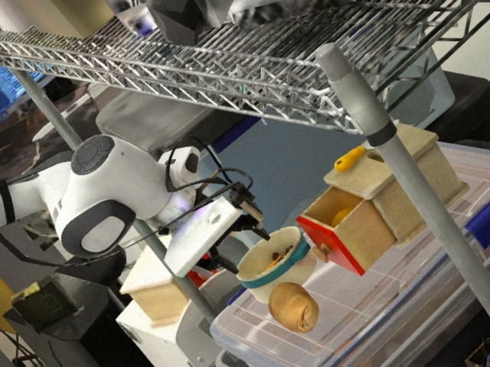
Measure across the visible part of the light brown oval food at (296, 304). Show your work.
True size ≈ 6.2 cm
Edge pixels: (279, 322), (308, 293)
Size in pixels = √((308 - 279)² + (322 - 293)²) = 41 px
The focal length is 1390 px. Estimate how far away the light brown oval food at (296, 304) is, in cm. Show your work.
Depth = focal length · true size / size in pixels = 1390 · 6.2 / 41 = 210.2 cm
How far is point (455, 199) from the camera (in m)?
2.106
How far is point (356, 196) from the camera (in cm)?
218.1
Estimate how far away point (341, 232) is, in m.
2.057
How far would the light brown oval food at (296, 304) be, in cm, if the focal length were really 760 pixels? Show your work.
Depth = focal length · true size / size in pixels = 760 · 6.2 / 41 = 114.9 cm
